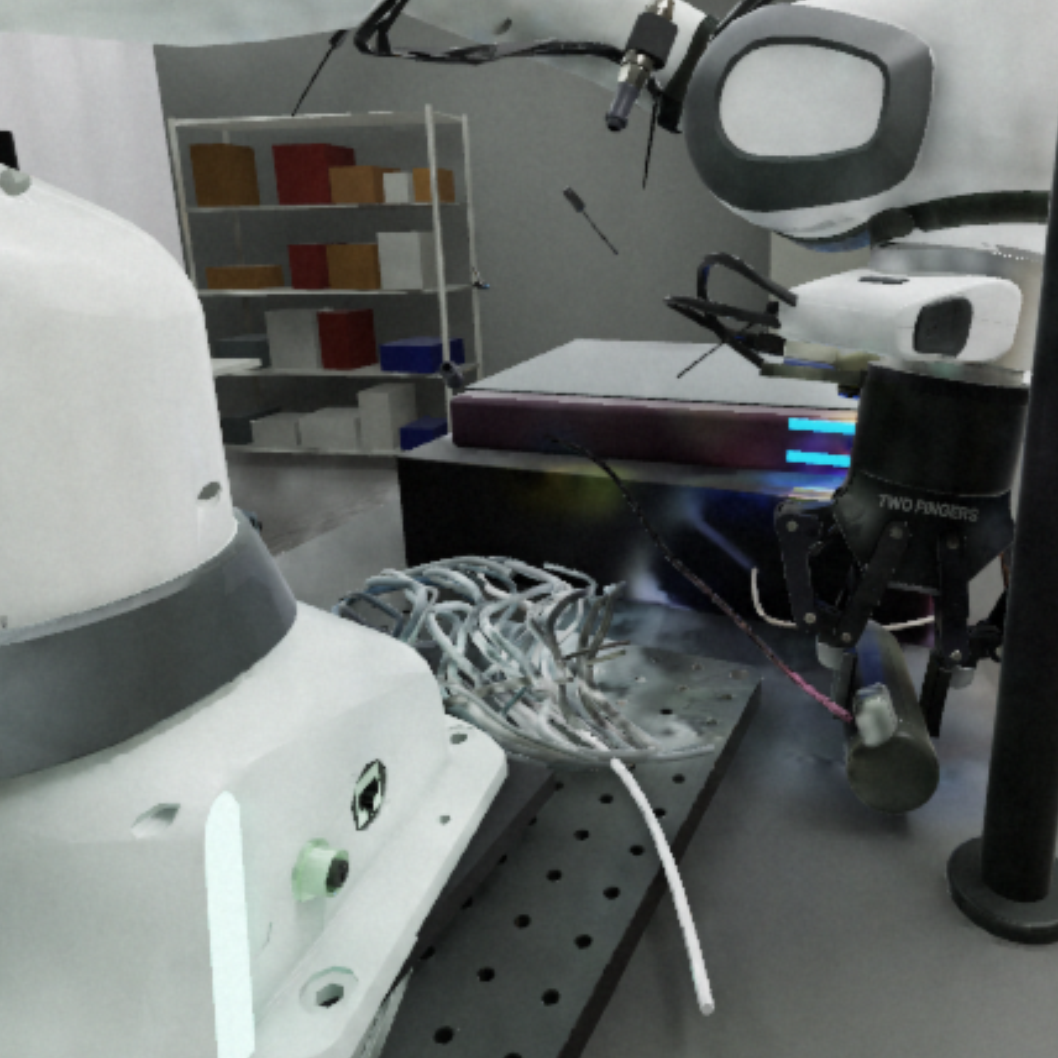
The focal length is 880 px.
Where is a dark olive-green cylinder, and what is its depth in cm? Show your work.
Position in the image: (898, 725)
Opposite edges: (842, 731), (919, 706)
Apparent size = √((919 − 842)² + (731 − 706)²) = 81 px
Real size ≈ 3.9 cm
Depth = focal length × real size / apparent size = 880 × 3.9 / 81 = 42.4 cm
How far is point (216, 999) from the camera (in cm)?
23.1
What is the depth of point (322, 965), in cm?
26.9
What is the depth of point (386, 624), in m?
0.567
